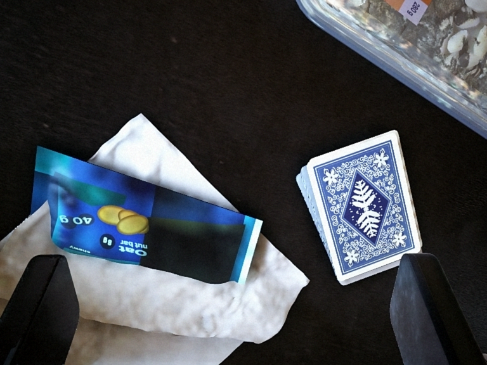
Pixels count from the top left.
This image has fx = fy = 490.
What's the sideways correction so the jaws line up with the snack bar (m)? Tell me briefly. Best guess: 0.06 m left.
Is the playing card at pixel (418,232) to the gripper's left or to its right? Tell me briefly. I'm going with right.
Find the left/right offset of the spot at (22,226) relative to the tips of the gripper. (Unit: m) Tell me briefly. Should be 0.13 m left.
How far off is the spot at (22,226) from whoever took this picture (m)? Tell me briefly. It's 0.29 m away.
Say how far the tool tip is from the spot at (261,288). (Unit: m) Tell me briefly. Approximately 0.22 m.
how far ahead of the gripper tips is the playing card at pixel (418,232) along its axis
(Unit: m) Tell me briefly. I'd say 0.17 m.
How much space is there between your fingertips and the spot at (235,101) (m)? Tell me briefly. About 0.20 m.
